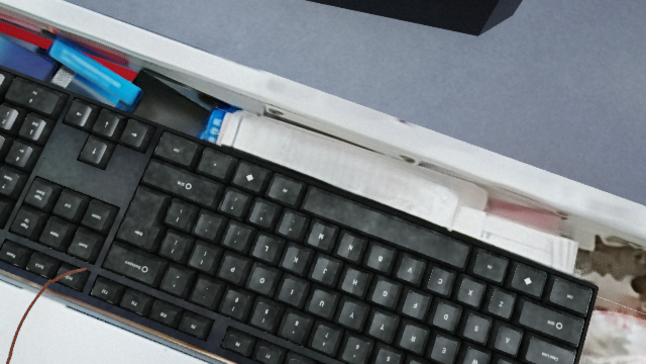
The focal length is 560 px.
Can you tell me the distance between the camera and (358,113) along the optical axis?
0.357 m

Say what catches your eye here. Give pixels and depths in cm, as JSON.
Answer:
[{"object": "blue marker", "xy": [90, 72], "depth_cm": 38.5}, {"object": "red strip", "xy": [24, 33], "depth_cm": 40.0}]

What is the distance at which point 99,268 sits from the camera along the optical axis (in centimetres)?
34.4

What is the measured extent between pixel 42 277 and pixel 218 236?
0.358 feet

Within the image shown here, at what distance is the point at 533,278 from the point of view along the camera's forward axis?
0.341 metres

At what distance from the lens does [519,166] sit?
0.351 metres

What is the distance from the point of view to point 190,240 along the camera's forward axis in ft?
1.132

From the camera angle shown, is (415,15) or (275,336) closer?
(275,336)

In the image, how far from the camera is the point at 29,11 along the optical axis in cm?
36.8

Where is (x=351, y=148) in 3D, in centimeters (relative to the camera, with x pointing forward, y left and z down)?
(39.4, -2.0, -2.4)

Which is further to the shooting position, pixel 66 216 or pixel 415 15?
pixel 415 15

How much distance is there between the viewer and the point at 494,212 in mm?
385

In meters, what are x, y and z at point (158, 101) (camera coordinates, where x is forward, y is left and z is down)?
(0.389, 0.113, -0.055)

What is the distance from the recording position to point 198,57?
1.191 ft

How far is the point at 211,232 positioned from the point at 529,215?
0.214 m

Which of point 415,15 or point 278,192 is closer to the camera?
point 278,192

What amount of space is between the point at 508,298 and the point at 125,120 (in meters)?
0.264

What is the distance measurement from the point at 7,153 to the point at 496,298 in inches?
12.53
